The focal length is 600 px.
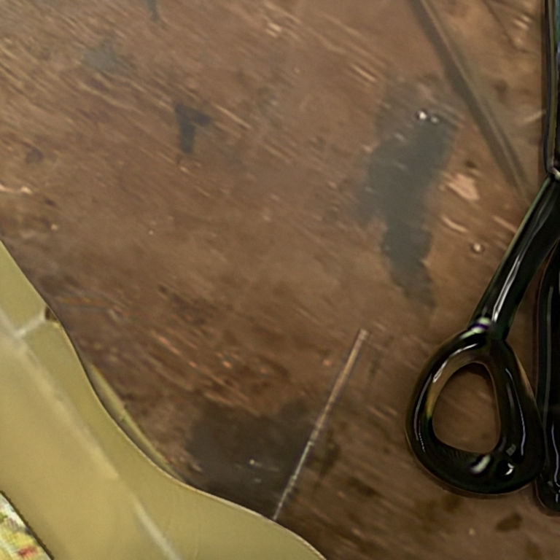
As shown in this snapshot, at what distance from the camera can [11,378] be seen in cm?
19.4

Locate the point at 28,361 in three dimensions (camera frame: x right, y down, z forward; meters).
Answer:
(-0.081, 0.026, 0.194)

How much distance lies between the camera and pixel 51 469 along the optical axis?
194mm

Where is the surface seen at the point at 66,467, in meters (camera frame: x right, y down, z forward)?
(-0.069, 0.060, 0.194)

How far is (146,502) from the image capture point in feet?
0.640

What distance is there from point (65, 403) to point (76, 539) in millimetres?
44

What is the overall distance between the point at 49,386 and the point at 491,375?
14.3cm

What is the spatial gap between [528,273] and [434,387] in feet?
0.152

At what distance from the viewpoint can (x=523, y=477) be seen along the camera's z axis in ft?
0.613

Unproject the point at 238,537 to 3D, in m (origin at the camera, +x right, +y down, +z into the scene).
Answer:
(-0.013, 0.083, 0.196)

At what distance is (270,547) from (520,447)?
0.086 metres

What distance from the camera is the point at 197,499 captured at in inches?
7.70

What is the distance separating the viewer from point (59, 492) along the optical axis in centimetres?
19.4

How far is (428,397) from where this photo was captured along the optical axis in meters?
0.187

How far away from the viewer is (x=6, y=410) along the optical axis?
0.194 m

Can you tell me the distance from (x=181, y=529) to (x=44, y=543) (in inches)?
1.72

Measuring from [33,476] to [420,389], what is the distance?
12.7 centimetres

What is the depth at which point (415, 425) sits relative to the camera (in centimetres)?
18.9
